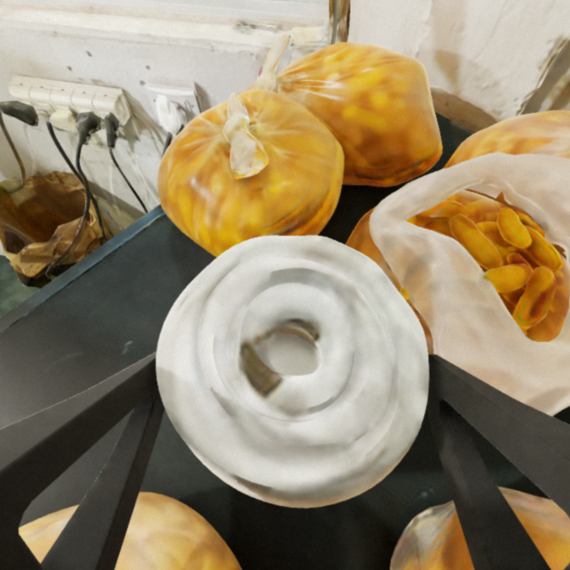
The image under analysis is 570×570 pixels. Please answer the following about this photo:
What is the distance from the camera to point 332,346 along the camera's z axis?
10.6 cm

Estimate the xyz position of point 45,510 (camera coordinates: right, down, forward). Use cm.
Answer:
(-16.4, 15.4, 22.8)

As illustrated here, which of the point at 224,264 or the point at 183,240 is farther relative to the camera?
the point at 183,240

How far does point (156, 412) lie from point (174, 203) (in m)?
0.181

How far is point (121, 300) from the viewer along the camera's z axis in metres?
0.298

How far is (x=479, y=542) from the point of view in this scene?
83mm

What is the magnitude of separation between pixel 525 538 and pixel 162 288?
0.937 ft

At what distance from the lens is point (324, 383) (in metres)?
0.100

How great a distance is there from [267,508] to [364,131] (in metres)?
0.292

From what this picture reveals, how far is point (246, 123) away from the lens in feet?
0.732

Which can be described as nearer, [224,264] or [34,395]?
[224,264]

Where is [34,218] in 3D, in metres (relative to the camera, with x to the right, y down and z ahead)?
(-0.769, -0.205, 1.012)

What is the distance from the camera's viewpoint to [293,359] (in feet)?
0.509

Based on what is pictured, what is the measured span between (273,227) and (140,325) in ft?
0.499

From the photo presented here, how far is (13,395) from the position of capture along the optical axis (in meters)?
0.263

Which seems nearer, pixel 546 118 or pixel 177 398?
pixel 177 398

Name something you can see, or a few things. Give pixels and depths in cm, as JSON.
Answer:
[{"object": "white wall power strip", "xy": [66, 98], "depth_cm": 60.5}, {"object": "tied clear snack bag", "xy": [370, 89], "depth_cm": 27.1}, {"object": "orange-yellow snack", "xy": [535, 300], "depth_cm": 17.7}]

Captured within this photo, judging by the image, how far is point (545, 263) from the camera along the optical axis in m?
0.200
